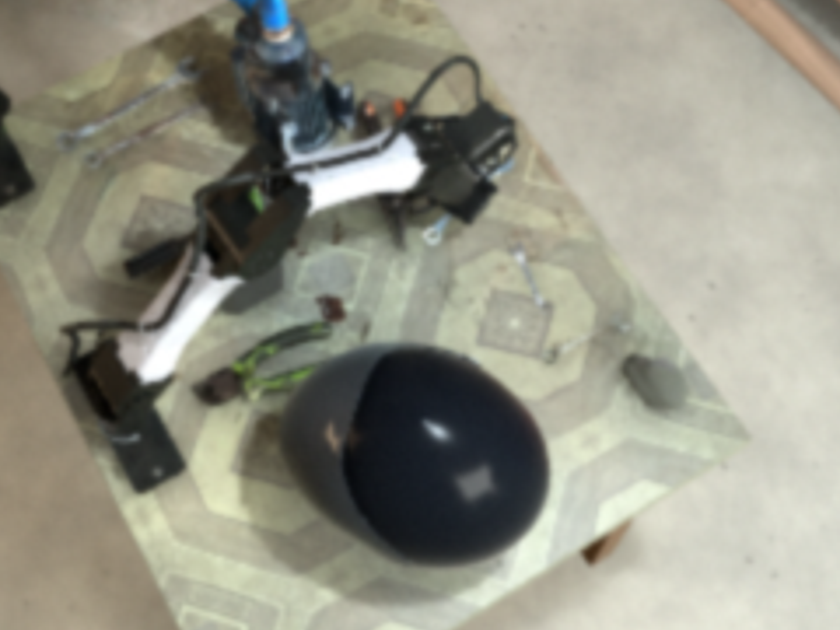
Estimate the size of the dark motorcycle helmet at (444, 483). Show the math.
Actual size ~ 28.3 cm
Edges: (325, 364), (510, 549)
Size in pixels = sqrt((510 - 325)**2 + (549 - 364)**2) = 262 px
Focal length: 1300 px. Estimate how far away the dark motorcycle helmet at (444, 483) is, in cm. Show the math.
Depth = focal length * actual size / size in pixels = 1300 * 28.3 / 262 = 140.4 cm
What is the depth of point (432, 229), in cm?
174.9
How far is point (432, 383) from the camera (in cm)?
138.9
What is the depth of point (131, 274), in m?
1.727
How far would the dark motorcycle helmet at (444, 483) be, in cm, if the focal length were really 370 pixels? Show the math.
Depth = focal length * actual size / size in pixels = 370 * 28.3 / 262 = 40.0 cm
